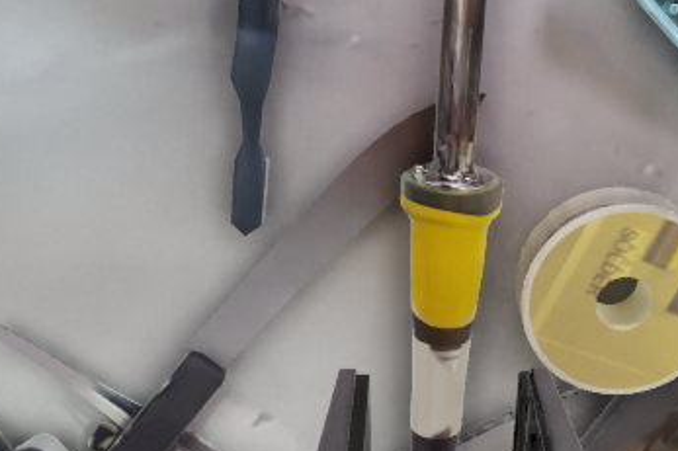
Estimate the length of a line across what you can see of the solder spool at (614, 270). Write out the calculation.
True span ≈ 6.7 cm
Opposite edges: (588, 191), (653, 388)
Span in the image = √((653 - 588)² + (388 - 191)²) = 207 px
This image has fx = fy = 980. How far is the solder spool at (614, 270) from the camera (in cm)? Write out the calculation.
Distance from the camera = focal length × true span / span in the image = 980 × 6.7 / 207 = 31.7 cm
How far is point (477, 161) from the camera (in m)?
0.31
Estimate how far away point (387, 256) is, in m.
0.32
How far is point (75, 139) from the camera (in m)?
0.31
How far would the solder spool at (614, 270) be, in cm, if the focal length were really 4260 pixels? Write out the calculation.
Distance from the camera = focal length × true span / span in the image = 4260 × 6.7 / 207 = 137.9 cm
